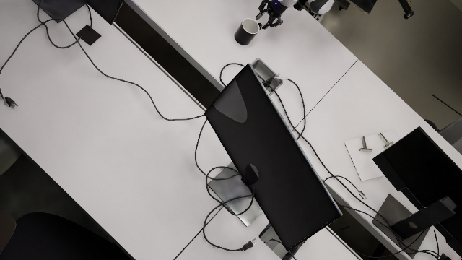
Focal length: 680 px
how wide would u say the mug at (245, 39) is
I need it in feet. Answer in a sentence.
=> It's about 0.3 feet across.
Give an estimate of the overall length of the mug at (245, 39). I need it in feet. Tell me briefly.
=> Roughly 0.4 feet.
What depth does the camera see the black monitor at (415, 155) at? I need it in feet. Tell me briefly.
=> Estimated at 8.7 feet.
